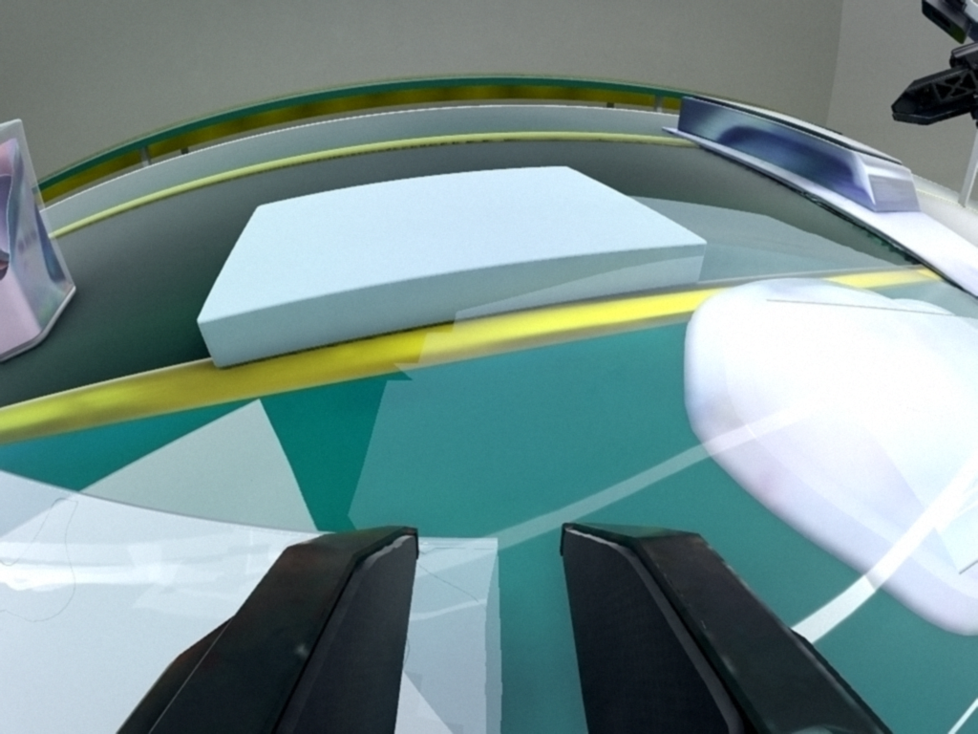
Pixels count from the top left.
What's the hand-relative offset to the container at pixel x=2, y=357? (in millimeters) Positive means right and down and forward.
[-286, -24, 80]
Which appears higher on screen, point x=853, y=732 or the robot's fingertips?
the robot's fingertips
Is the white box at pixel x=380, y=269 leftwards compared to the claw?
yes
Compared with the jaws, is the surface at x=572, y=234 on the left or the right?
right
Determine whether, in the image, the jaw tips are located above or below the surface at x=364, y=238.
below
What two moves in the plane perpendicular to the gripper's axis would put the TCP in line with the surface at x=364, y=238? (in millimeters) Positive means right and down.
[-52, -67]
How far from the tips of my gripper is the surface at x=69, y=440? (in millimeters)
156
